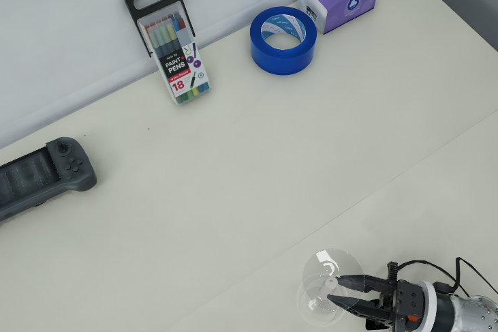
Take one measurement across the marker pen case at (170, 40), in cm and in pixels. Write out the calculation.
True size ≈ 8.3 cm
Edges: (146, 51), (194, 31)
Size in the image = √((194 − 146)² + (51 − 31)²) = 52 px
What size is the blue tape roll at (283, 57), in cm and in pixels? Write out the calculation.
True size ≈ 12.9 cm
Edges: (283, 6), (283, 75)
Size in the image = 75 − 6 = 69 px
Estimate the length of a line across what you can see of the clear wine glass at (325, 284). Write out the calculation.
True size ≈ 6.5 cm
Edges: (305, 264), (348, 308)
Size in the image = √((348 − 305)² + (308 − 264)²) = 62 px
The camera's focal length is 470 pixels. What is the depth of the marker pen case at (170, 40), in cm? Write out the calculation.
Depth = focal length × true size / size in the image = 470 × 8.3 / 52 = 75.0 cm
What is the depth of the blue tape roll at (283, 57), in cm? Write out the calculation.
Depth = focal length × true size / size in the image = 470 × 12.9 / 69 = 87.9 cm
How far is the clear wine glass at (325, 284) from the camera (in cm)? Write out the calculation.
Depth = focal length × true size / size in the image = 470 × 6.5 / 62 = 49.3 cm
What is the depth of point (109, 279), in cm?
68.8
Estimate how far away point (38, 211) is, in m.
0.728
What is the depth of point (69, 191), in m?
0.743
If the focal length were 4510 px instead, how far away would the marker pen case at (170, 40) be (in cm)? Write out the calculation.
Depth = focal length × true size / size in the image = 4510 × 8.3 / 52 = 719.9 cm
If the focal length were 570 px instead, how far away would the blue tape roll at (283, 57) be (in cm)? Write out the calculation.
Depth = focal length × true size / size in the image = 570 × 12.9 / 69 = 106.6 cm
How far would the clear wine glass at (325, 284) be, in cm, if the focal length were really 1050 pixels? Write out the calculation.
Depth = focal length × true size / size in the image = 1050 × 6.5 / 62 = 110.1 cm
